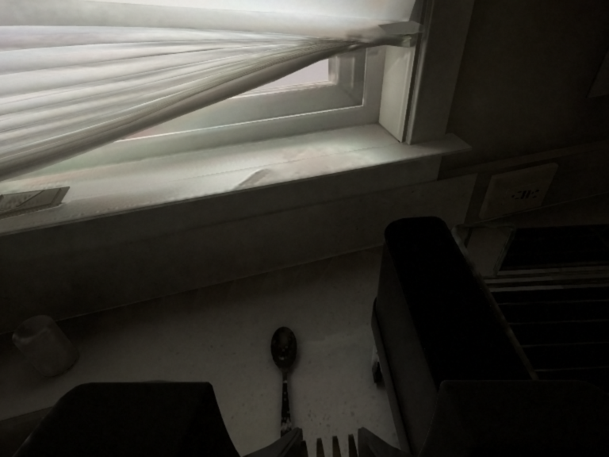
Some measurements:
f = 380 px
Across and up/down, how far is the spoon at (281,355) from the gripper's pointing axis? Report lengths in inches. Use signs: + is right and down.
[-1.9, 7.4]

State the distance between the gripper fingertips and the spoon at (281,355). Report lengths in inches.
12.8

